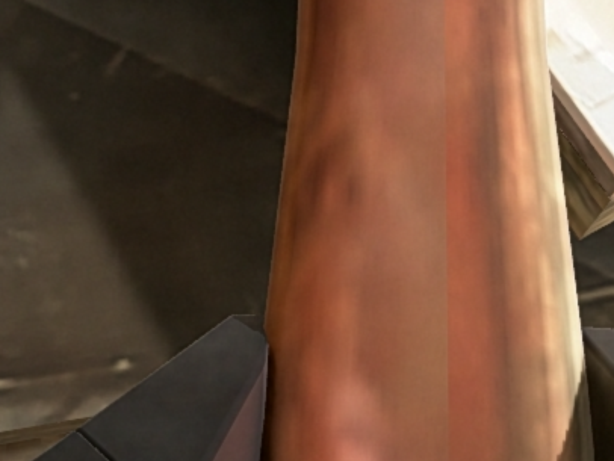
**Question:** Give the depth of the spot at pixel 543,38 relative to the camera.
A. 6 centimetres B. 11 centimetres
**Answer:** B. 11 centimetres

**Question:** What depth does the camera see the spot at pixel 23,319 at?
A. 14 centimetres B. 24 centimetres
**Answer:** B. 24 centimetres

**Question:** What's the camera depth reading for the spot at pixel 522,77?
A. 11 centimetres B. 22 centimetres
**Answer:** A. 11 centimetres

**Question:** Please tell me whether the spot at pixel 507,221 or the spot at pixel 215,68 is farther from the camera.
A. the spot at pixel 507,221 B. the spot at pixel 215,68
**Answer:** B. the spot at pixel 215,68

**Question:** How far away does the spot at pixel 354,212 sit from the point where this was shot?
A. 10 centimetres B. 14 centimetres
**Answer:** A. 10 centimetres

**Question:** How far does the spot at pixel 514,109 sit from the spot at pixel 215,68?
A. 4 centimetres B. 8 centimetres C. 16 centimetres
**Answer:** C. 16 centimetres

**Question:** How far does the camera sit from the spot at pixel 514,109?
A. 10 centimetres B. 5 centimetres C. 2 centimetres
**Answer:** A. 10 centimetres

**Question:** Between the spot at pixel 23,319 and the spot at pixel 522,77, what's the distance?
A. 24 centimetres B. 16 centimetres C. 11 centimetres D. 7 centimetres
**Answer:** B. 16 centimetres

